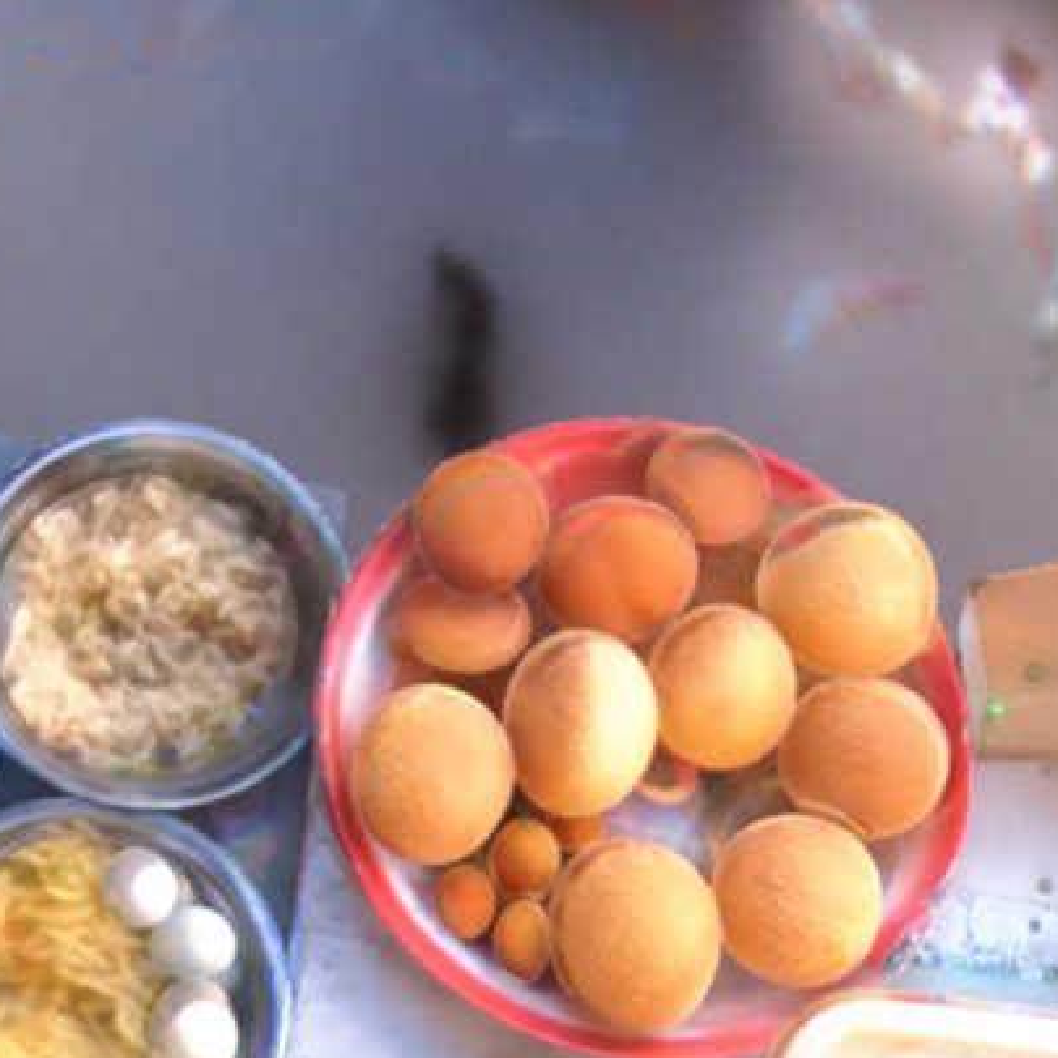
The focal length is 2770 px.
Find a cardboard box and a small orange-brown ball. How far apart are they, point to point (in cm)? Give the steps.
Cardboard box: at (1048, 628), depth: about 158.6 cm
Small orange-brown ball: at (515, 855), depth: about 150.9 cm
Offset in the image plane: about 33.2 cm
Depth offset = 158.6 - 150.9 = 7.7 cm
Total distance = sqrt(offset in the image plane^2 + depth offset^2) = sqrt(33.2^2 + 7.7^2) = 34.1 cm
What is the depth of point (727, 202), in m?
2.643
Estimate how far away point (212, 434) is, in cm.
164.5
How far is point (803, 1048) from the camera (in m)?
1.392
